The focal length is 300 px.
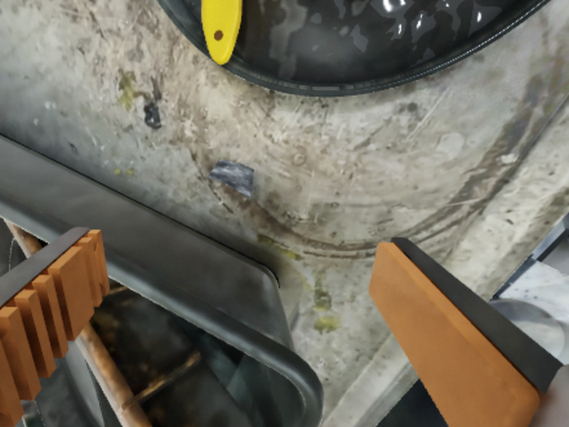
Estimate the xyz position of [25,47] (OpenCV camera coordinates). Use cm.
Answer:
(-25.9, -16.5, 27.0)

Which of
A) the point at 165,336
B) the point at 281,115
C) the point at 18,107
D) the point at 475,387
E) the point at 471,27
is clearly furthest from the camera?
the point at 18,107

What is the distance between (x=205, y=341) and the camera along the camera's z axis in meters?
0.365

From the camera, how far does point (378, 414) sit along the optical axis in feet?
1.091

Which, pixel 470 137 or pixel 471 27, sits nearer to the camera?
pixel 471 27

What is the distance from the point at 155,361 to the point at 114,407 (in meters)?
0.036

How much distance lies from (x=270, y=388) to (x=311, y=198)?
162 millimetres

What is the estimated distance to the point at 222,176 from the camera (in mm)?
276

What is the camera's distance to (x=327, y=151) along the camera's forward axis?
0.254 meters

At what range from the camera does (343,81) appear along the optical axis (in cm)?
21.3

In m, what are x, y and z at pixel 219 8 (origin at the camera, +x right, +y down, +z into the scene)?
(-0.041, -0.126, 0.181)

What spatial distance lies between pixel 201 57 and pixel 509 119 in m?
0.229

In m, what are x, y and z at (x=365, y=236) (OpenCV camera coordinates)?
(0.068, 0.020, 0.276)

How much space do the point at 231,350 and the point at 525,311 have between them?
1.965 ft

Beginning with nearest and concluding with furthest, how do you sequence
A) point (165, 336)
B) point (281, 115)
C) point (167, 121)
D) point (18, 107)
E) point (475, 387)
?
point (475, 387)
point (165, 336)
point (281, 115)
point (167, 121)
point (18, 107)

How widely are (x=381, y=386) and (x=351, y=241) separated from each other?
6.21 inches

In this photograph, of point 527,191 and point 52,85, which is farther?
point 52,85

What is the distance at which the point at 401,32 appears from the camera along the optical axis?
0.196 meters

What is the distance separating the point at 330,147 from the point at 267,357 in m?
0.163

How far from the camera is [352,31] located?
0.656ft

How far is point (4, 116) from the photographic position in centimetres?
30.7

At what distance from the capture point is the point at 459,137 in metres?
0.233
